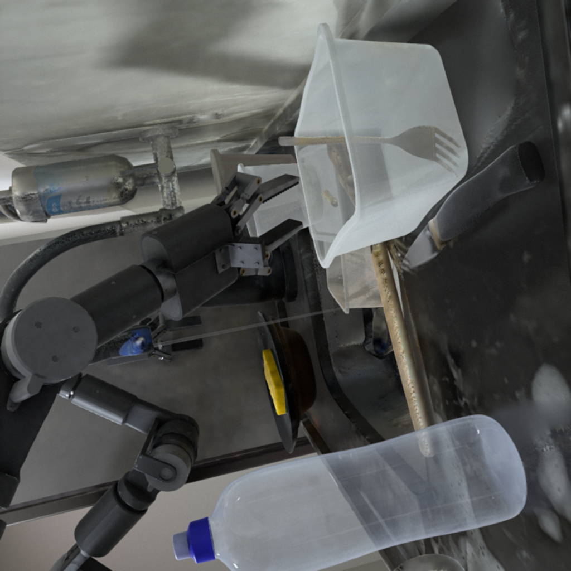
Operator: Of the translucent bottle at 361,501 and the wall tap at 101,180, which lies nearer to the camera?
Robot: translucent bottle
Operator: Find the depth of the translucent food box at 403,142. Use meters. Leave out the unit.
Robot: 0.358
Operator: Please determine whether the dark handled knife at 499,184 is closer to the camera than the flexible tap spout at 6,308. Reply YES or NO.
Robot: YES
Operator: How distant is the wall tap at 101,180 from the translucent bottle at 361,501, in meters? Leave out the unit.
Robot: 0.481
Operator: Tell me how far into the scene the spot at 240,390 sits, measured from the camera. Use meters. Leave out the unit.
Robot: 1.279
Operator: Distance of the spot at 125,434 from the lens, in meters? Leave out the unit.
Robot: 1.244
